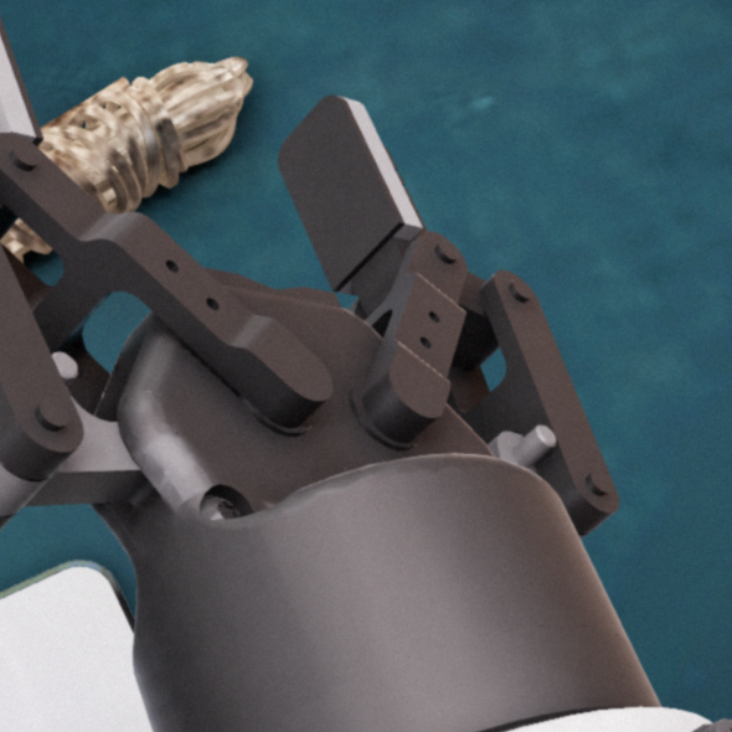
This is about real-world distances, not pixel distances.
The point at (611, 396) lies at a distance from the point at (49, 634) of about 22.3 cm.
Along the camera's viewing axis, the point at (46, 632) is 69.0 cm out.
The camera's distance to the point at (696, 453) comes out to 74.4 cm.
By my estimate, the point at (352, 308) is 40.4 cm from the camera.
